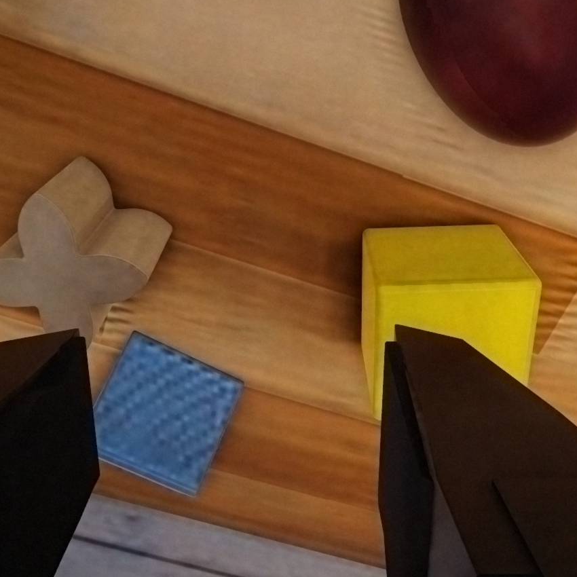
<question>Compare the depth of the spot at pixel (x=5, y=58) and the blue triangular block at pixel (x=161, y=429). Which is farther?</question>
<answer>The blue triangular block at pixel (x=161, y=429)</answer>
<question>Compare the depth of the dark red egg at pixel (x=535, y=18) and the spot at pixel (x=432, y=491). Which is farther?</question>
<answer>The dark red egg at pixel (x=535, y=18)</answer>
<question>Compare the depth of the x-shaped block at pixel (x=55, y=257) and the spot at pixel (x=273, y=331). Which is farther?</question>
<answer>The spot at pixel (x=273, y=331)</answer>
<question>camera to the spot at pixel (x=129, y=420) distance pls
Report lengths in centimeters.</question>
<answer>14.3 centimeters</answer>
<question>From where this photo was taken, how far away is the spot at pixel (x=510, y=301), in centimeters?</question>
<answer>11.2 centimeters</answer>
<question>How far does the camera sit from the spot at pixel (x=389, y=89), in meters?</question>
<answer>0.124 meters</answer>
